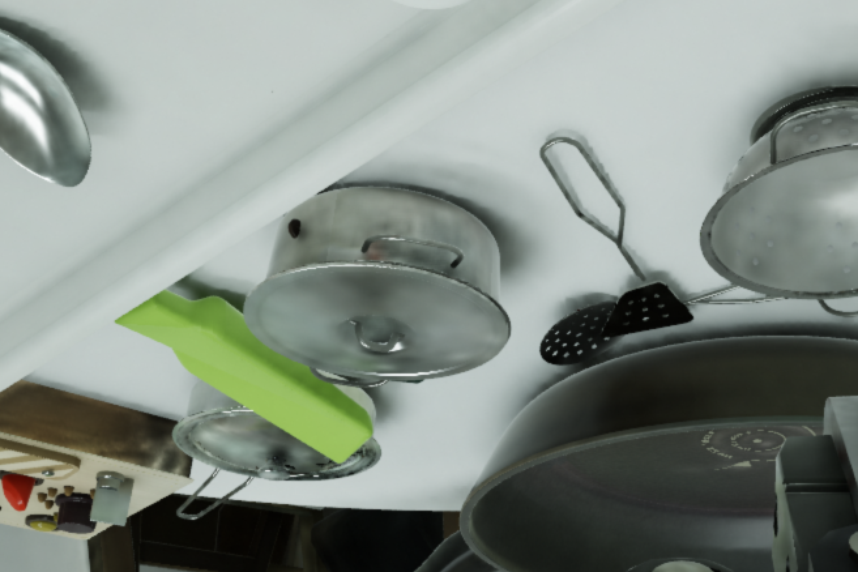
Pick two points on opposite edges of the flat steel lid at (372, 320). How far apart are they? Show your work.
Real size ≈ 9.9 cm
Edges: (243, 314), (507, 328)
Size in pixels = sqrt((507 - 243)^2 + (328 - 314)^2) = 264 px
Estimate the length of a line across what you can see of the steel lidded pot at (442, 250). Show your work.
Real size ≈ 8.4 cm
Edges: (282, 219), (500, 276)
Size in pixels = sqrt((500 - 282)^2 + (276 - 219)^2) = 225 px
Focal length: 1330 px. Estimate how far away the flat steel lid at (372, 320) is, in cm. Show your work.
Depth = focal length * real size / size in pixels = 1330 * 9.9 / 264 = 49.9 cm
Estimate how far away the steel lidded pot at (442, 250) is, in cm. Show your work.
Depth = focal length * real size / size in pixels = 1330 * 8.4 / 225 = 49.7 cm
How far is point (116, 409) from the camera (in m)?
0.683
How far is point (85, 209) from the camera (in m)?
0.504
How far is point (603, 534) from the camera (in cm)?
79.4
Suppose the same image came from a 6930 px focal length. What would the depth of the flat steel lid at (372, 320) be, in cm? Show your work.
Depth = focal length * real size / size in pixels = 6930 * 9.9 / 264 = 259.9 cm
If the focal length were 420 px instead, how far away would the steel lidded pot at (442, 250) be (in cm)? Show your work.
Depth = focal length * real size / size in pixels = 420 * 8.4 / 225 = 15.7 cm
